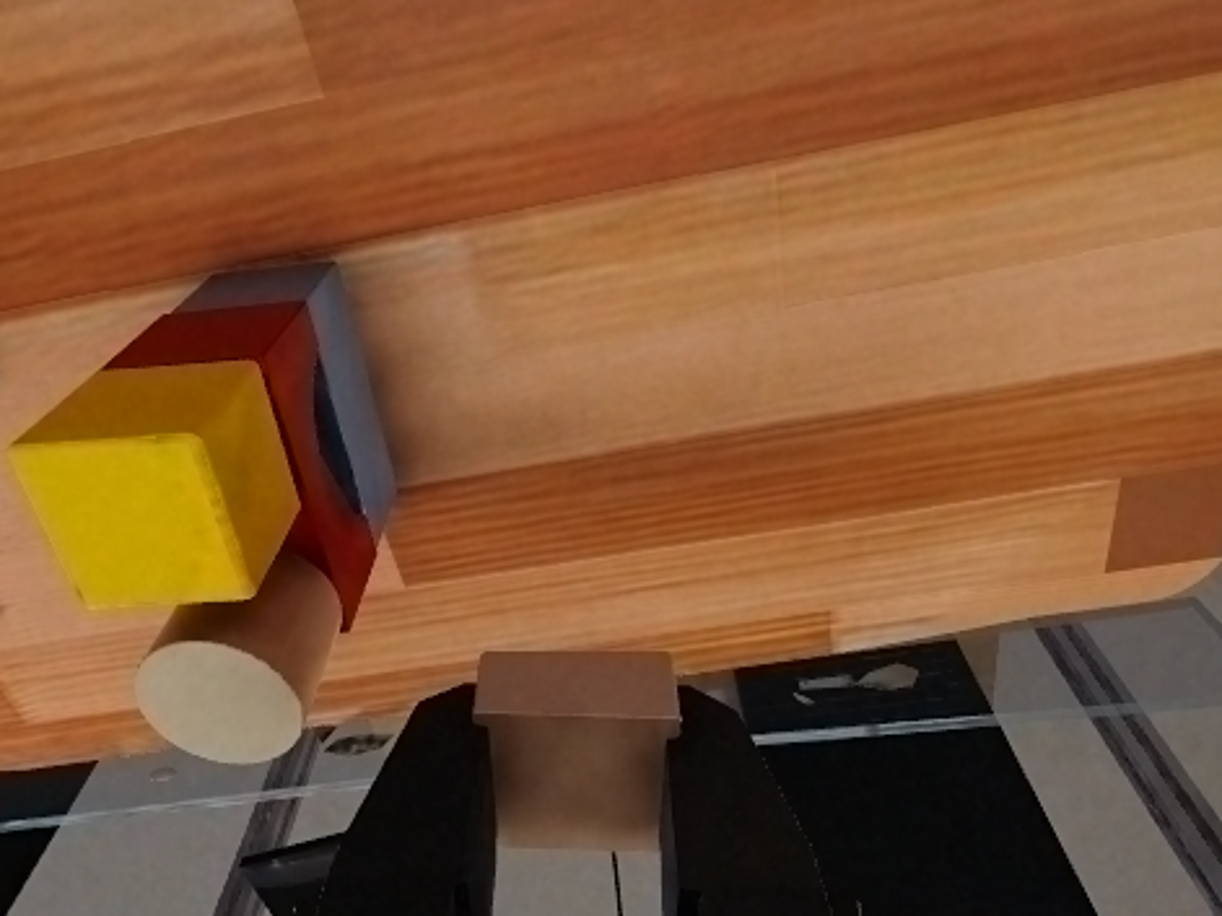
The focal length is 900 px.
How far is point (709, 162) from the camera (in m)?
0.186
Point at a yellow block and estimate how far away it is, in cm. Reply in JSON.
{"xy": [120, 468], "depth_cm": 12.9}
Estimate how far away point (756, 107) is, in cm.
18.0
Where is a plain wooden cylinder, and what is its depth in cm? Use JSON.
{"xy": [263, 686], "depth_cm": 15.2}
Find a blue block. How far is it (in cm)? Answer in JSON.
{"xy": [351, 468], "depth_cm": 19.6}
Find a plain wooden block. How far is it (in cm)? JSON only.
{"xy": [618, 725], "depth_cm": 12.7}
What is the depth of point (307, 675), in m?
0.158
